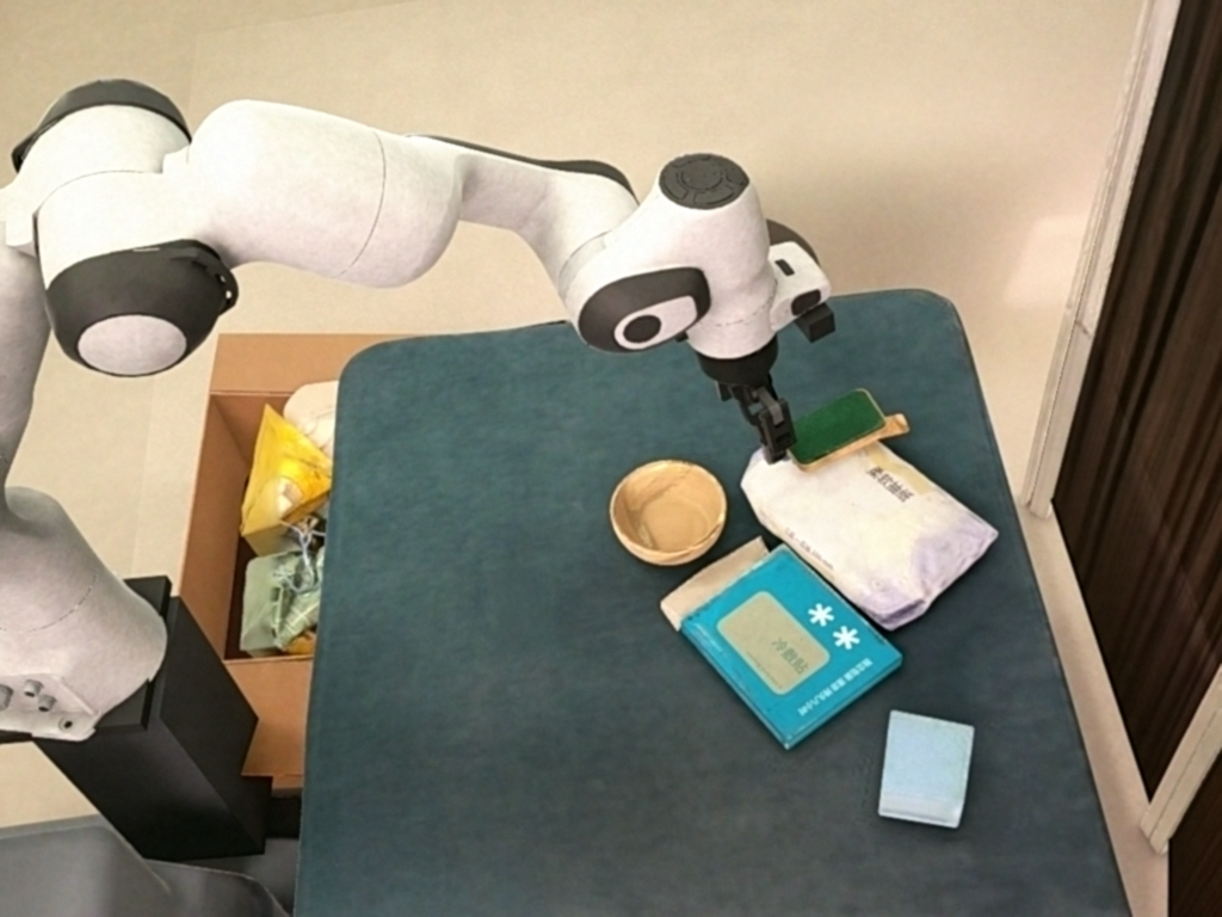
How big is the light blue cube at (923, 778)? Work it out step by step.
Physical span ≈ 9.0 cm
Edge pixels: (918, 821), (932, 719)
Span in the image = √((932 − 918)² + (821 − 719)²) = 103 px
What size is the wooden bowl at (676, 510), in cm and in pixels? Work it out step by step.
Physical span ≈ 11.5 cm
Edge pixels: (611, 512), (725, 512)
Span in the image = 725 − 611 = 114 px
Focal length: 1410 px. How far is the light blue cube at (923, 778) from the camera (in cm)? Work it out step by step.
Depth = focal length × physical span ÷ span in the image = 1410 × 9.0 ÷ 103 = 123.2 cm
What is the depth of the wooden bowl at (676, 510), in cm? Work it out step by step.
Depth = focal length × physical span ÷ span in the image = 1410 × 11.5 ÷ 114 = 142.2 cm
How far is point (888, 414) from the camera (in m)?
1.51
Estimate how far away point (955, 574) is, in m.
1.36
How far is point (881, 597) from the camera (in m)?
1.34
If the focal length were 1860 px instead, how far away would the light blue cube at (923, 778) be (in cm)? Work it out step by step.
Depth = focal length × physical span ÷ span in the image = 1860 × 9.0 ÷ 103 = 162.5 cm
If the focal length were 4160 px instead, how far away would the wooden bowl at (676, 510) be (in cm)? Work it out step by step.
Depth = focal length × physical span ÷ span in the image = 4160 × 11.5 ÷ 114 = 419.6 cm
